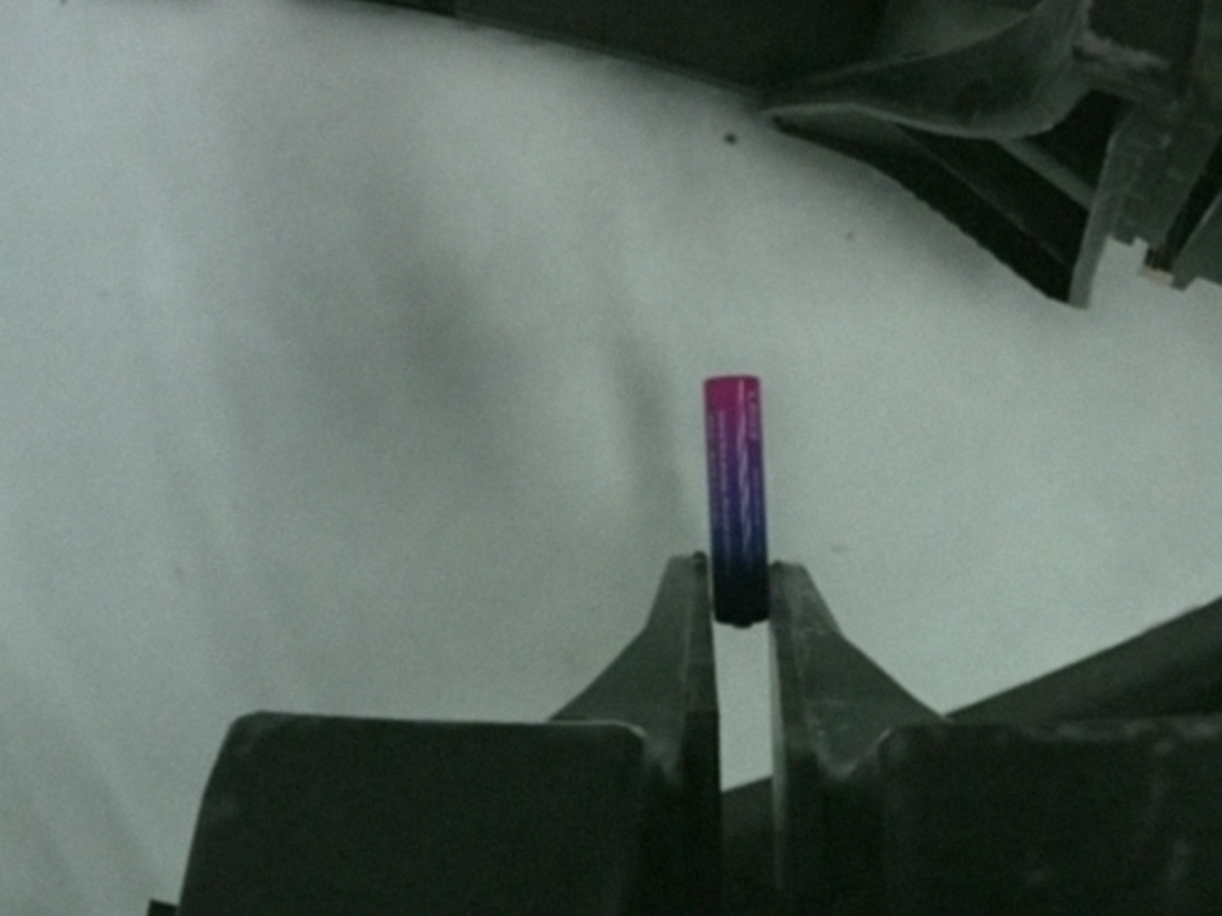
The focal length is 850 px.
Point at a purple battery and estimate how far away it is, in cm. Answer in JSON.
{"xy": [728, 567], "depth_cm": 14.5}
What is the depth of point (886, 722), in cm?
7.7
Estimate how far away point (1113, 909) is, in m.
0.028
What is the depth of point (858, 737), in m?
0.072
